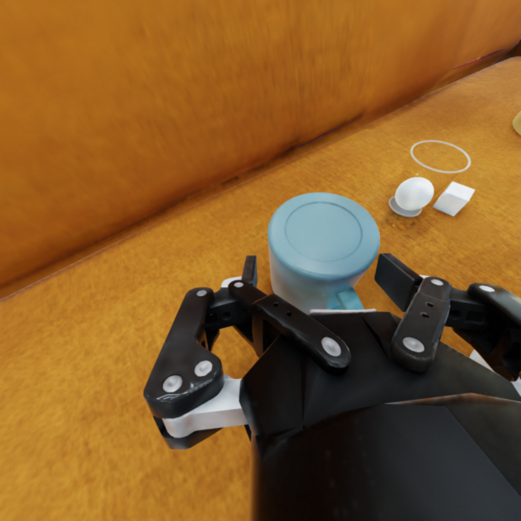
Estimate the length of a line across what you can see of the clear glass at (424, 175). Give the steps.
Physical span ≈ 4.9 cm
Opposite edges: (408, 158), (440, 192)
Span in the image = sqrt((440 - 408)^2 + (192 - 158)^2) = 47 px
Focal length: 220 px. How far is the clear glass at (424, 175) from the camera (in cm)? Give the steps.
Depth = focal length * physical span / span in the image = 220 * 4.9 / 47 = 22.9 cm
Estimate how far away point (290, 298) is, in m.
0.19
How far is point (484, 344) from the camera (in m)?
0.10
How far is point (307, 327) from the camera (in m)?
0.08
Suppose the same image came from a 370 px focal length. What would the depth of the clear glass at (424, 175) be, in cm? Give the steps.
Depth = focal length * physical span / span in the image = 370 * 4.9 / 47 = 38.6 cm
